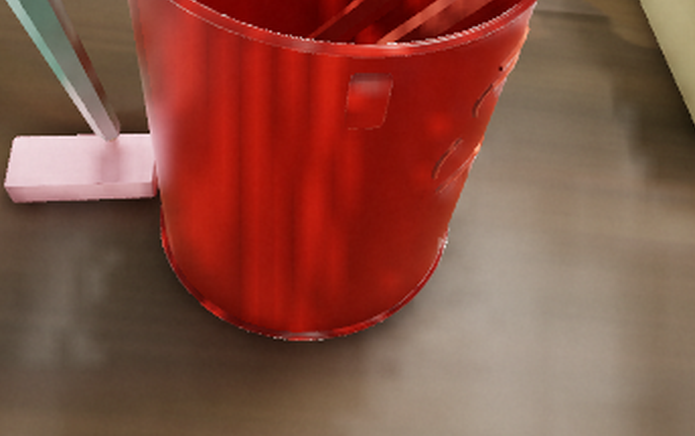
- Measure the straight-line distance from pixel (566, 266) to the pink eraser at (114, 179). Use metres. A rough figure will do.
= 0.16
- Can you tell if pixel (339, 408) is more than 0.3m away from the camera? True or false?
= False.
- Which is nearer in depth, the teal green pencil at (49, 13) or the pink eraser at (114, 179)?
= teal green pencil
